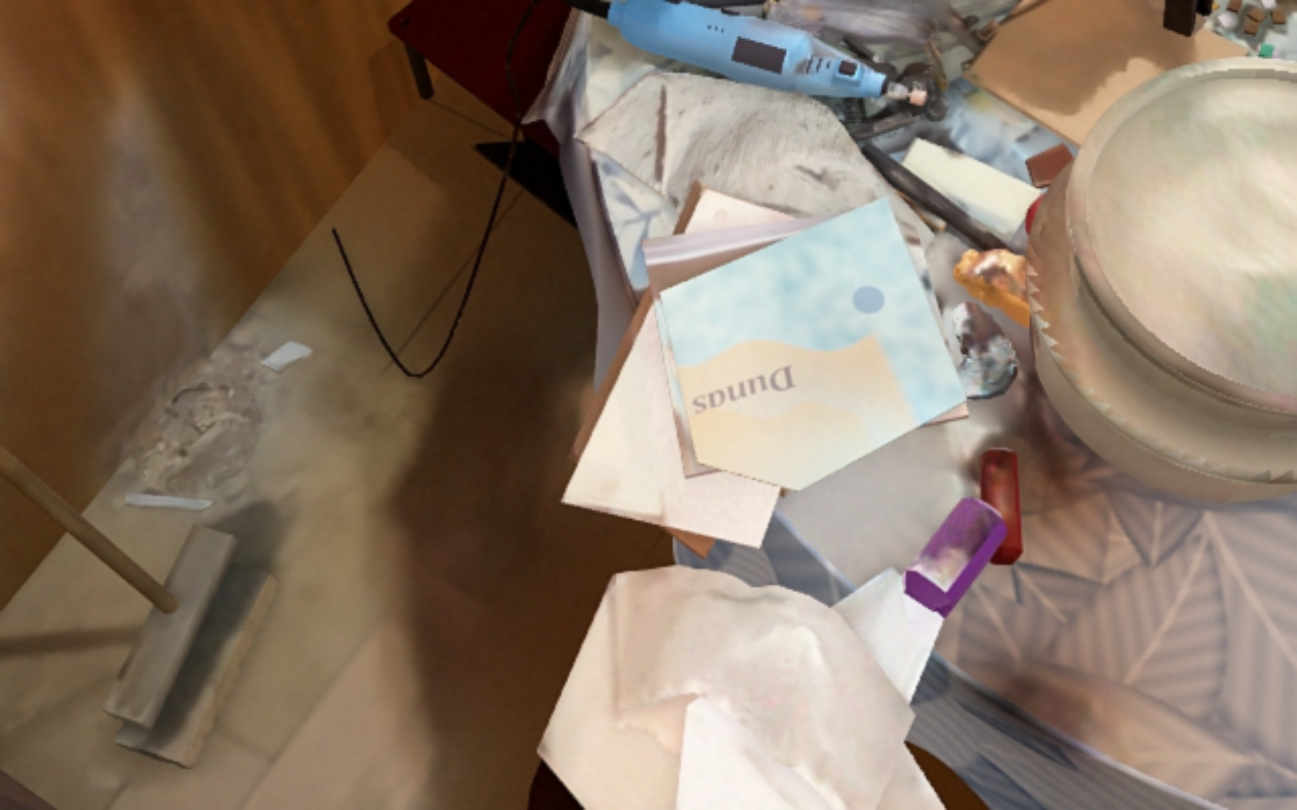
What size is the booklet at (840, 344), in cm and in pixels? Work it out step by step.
Real size ≈ 16.6 cm
Edge pixels: (685, 409), (929, 307)
Size in pixels = √((929 − 685)² + (409 − 307)²) = 264 px
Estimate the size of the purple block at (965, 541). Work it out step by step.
Real size ≈ 7.1 cm
Edge pixels: (918, 603), (992, 507)
Size in pixels = √((992 − 918)² + (603 − 507)²) = 121 px
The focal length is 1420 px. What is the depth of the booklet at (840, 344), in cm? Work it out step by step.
Depth = focal length × real size ÷ size in pixels = 1420 × 16.6 ÷ 264 = 89.3 cm
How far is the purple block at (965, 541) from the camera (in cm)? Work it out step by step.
Depth = focal length × real size ÷ size in pixels = 1420 × 7.1 ÷ 121 = 83.3 cm
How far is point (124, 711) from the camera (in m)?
1.557
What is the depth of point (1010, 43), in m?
1.025
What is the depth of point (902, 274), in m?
0.893
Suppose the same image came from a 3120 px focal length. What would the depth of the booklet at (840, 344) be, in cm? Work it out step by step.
Depth = focal length × real size ÷ size in pixels = 3120 × 16.6 ÷ 264 = 196.2 cm
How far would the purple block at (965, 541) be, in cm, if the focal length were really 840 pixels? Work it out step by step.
Depth = focal length × real size ÷ size in pixels = 840 × 7.1 ÷ 121 = 49.3 cm
